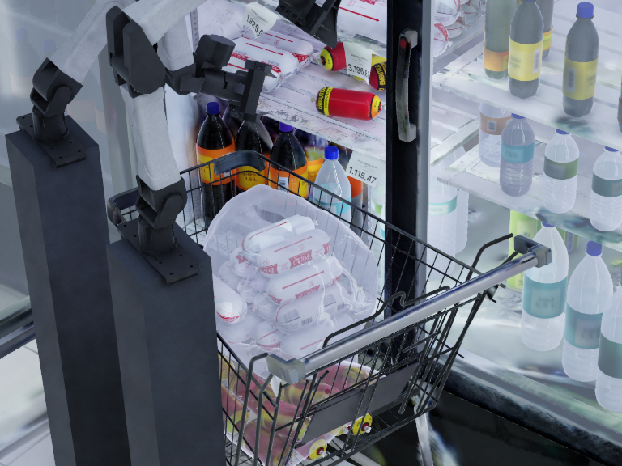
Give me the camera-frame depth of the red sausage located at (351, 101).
about 354 cm

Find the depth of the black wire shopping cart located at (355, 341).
about 281 cm

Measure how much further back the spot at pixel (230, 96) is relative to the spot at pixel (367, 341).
about 62 cm

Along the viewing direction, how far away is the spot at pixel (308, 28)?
about 284 cm

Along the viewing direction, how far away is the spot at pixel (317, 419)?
about 315 cm

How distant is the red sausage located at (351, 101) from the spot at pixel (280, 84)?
about 21 cm

